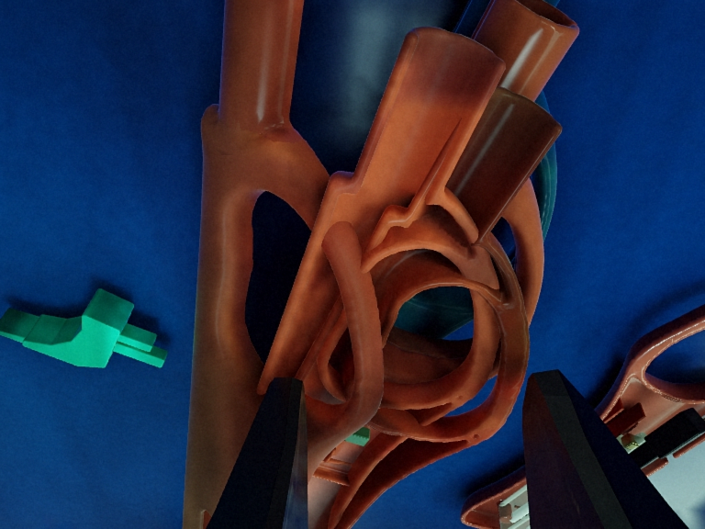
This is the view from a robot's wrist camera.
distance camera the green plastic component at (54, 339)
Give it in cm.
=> 14.3 cm
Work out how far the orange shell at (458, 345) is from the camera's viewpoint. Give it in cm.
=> 11.8 cm
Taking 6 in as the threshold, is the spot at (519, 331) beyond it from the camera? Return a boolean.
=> false
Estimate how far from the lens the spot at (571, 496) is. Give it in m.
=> 0.072 m
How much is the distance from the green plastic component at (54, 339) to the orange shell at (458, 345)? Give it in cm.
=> 10.1 cm
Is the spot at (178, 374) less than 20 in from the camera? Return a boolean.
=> true
